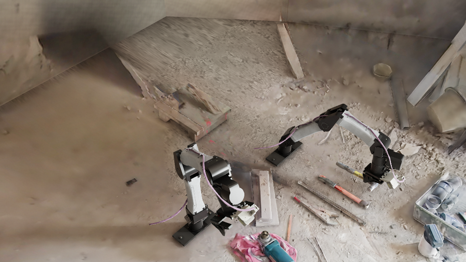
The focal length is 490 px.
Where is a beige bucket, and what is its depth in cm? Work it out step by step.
Position in the image: (455, 116)
Opposite edges: (443, 93), (450, 130)
Apparent size = √((450 - 443)² + (130 - 93)²) = 38 px
True size ≈ 19.5 cm
Distance from the camera = focal length · true size / apparent size = 490 · 19.5 / 38 = 251.4 cm
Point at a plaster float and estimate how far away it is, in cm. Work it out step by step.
Position in the image: (267, 201)
Opposite edges: (253, 198), (274, 196)
Apparent size = √((274 - 253)² + (198 - 196)²) = 21 px
True size ≈ 9.8 cm
Distance from the camera = focal length · true size / apparent size = 490 · 9.8 / 21 = 228.7 cm
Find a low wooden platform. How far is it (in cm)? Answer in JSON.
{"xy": [205, 118], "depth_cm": 254.7}
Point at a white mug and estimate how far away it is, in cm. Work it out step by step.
Position in the image: (423, 244)
Opposite edges: (420, 241), (438, 257)
Apparent size = √((438 - 420)² + (257 - 241)²) = 24 px
True size ≈ 9.2 cm
Distance from the camera = focal length · true size / apparent size = 490 · 9.2 / 24 = 187.8 cm
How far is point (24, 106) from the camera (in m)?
2.774
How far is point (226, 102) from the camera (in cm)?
278.1
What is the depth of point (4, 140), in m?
2.574
